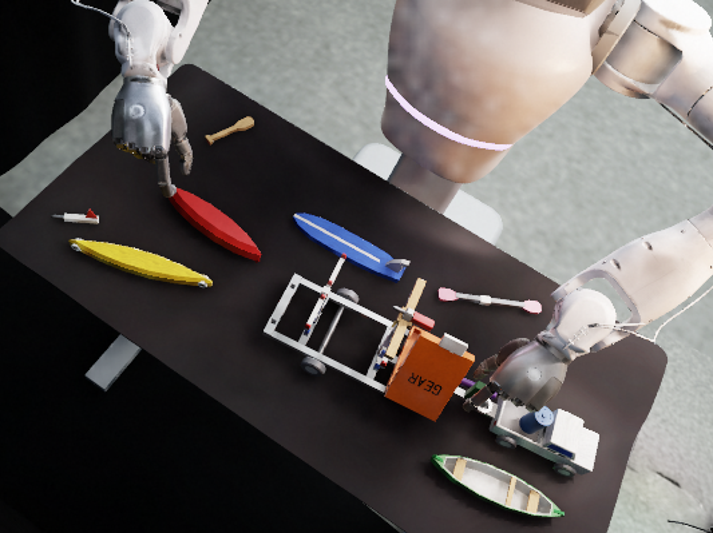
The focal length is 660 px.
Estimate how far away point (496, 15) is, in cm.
98.4
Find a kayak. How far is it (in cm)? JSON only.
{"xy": [138, 262], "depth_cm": 119.4}
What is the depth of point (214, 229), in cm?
124.0
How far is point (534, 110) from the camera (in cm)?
103.8
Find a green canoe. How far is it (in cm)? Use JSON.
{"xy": [495, 489], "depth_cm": 111.7}
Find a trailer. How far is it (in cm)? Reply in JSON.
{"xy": [432, 382], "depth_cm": 106.3}
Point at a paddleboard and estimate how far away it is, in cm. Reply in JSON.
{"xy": [341, 239], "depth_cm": 129.5}
